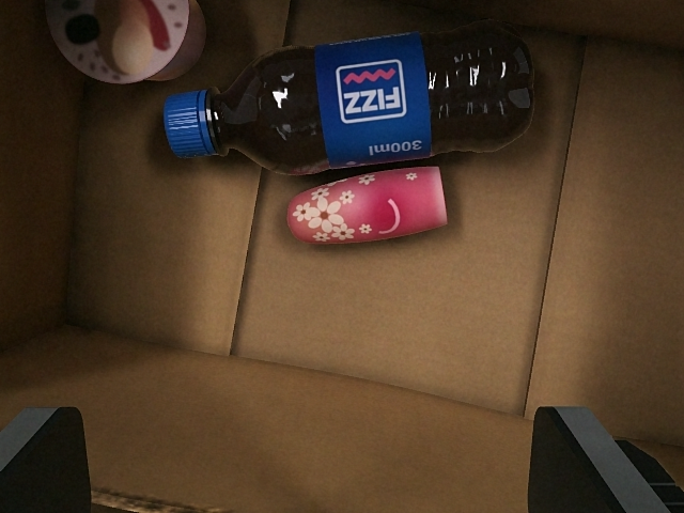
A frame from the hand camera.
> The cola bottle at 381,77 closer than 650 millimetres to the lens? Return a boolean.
True
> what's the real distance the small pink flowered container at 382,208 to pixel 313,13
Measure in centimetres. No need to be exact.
About 11 centimetres, straight-line.
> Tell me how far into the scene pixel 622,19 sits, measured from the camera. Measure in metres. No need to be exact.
Its depth is about 0.28 metres.
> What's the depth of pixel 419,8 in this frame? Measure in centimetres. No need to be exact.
31 centimetres, roughly.
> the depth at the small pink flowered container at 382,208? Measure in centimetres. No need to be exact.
29 centimetres or so.
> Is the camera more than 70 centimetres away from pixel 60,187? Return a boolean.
False
